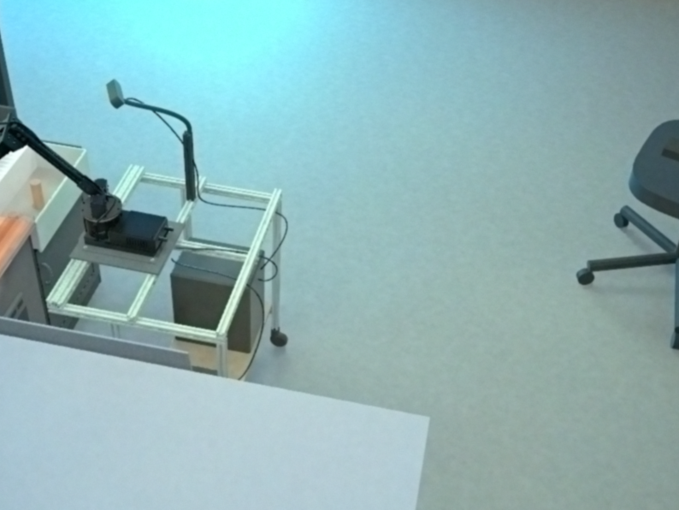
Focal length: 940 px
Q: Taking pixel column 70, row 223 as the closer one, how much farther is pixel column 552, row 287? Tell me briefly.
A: About 0.43 m.
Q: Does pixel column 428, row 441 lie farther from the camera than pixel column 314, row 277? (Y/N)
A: N
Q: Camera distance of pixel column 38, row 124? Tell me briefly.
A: 3.71 m.
